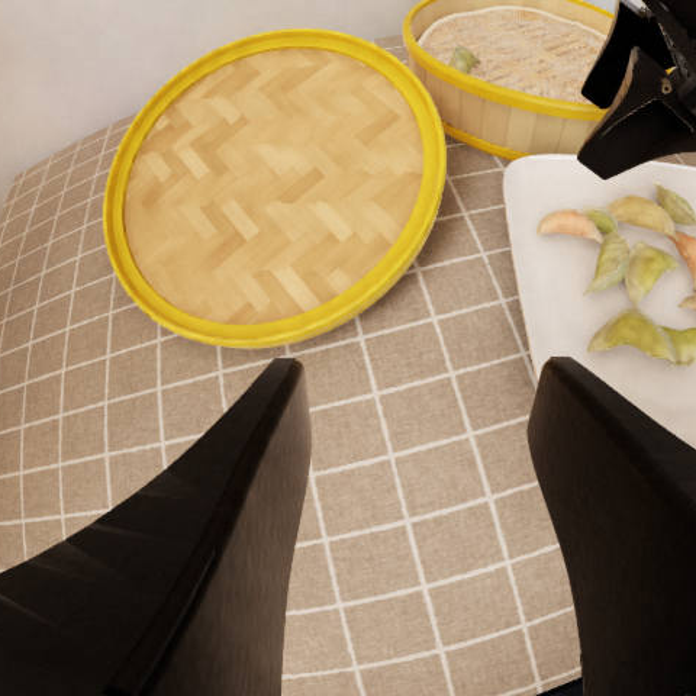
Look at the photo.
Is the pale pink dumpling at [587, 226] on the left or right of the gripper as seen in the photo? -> Right
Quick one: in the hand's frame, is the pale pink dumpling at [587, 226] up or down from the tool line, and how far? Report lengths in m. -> Down by 0.017 meters
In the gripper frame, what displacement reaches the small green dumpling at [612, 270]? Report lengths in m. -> Right by 0.144 meters; down by 0.036 meters; forward by 0.174 meters
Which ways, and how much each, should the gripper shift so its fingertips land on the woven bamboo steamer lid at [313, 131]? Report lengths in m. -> Left by 0.054 meters; up by 0.035 meters; forward by 0.265 meters
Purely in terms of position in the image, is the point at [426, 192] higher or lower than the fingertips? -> Higher
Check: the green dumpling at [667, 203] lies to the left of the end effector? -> No
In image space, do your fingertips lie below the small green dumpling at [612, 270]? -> Yes
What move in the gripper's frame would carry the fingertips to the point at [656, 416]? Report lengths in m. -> Right by 0.165 meters; down by 0.105 meters; forward by 0.108 meters
